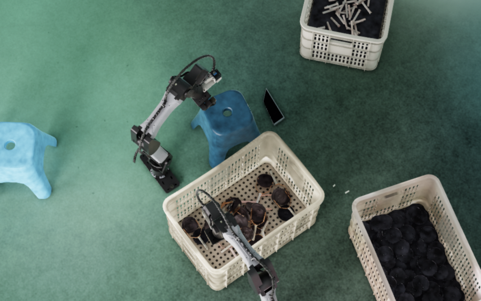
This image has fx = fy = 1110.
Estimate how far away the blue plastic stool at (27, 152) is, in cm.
444.0
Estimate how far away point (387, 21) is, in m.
4.46
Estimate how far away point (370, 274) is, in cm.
427.9
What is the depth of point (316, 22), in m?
4.68
